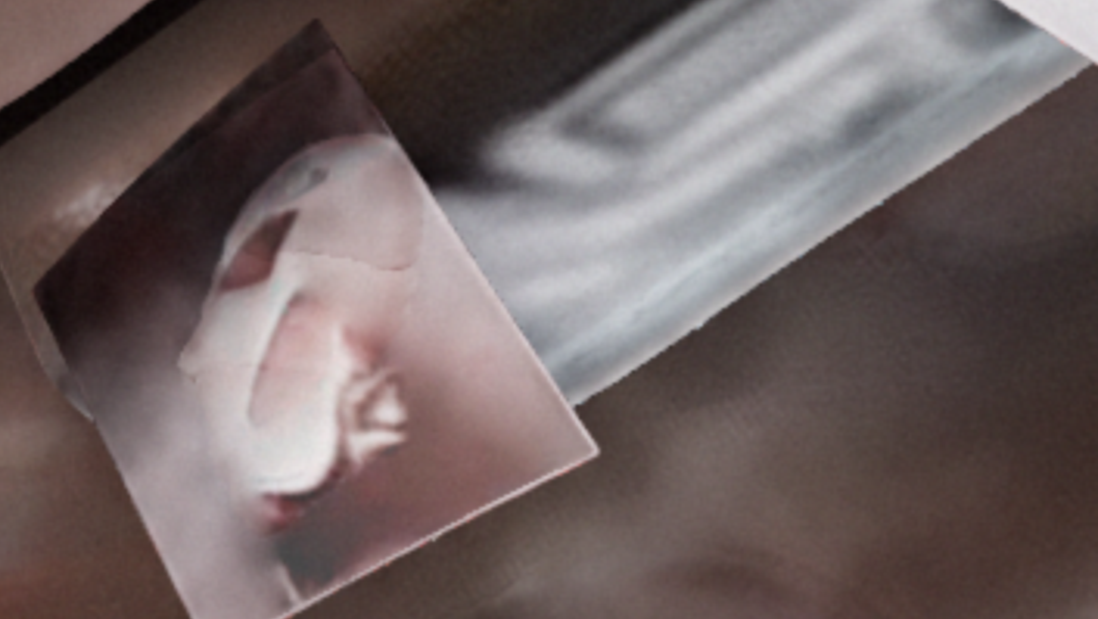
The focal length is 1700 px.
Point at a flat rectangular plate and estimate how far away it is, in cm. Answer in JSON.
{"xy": [94, 303], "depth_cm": 42.4}
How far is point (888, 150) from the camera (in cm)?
40.0
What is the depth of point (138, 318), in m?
0.417
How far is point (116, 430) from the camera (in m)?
0.407
